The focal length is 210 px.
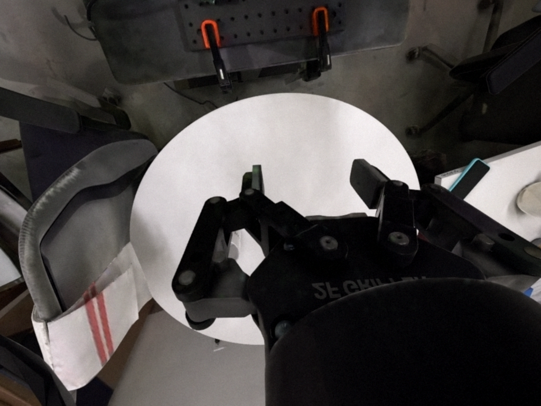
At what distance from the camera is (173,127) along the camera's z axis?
1157mm

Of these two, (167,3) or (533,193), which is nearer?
(167,3)

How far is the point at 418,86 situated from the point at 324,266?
1.60 m

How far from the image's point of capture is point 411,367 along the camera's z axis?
0.105 feet

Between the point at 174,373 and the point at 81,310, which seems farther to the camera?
the point at 174,373

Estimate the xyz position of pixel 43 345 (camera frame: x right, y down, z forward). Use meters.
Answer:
(-0.285, 0.179, 0.264)

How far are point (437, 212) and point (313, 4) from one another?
467 millimetres

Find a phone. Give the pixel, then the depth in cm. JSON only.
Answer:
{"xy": [466, 187], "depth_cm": 65.2}

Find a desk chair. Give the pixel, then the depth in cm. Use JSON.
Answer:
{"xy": [519, 80], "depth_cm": 78.1}

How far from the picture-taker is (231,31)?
1.284ft

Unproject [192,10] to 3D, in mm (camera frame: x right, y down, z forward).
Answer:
(-138, -341, 373)

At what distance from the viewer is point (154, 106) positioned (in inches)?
43.50

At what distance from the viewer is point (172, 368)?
1.16 m

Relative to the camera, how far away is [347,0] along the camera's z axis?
1.320 ft

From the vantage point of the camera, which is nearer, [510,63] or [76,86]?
[510,63]

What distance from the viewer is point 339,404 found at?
3.4cm

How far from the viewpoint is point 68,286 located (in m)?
0.33

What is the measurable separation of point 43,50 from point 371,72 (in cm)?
161.6

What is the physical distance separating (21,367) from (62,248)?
0.38 metres
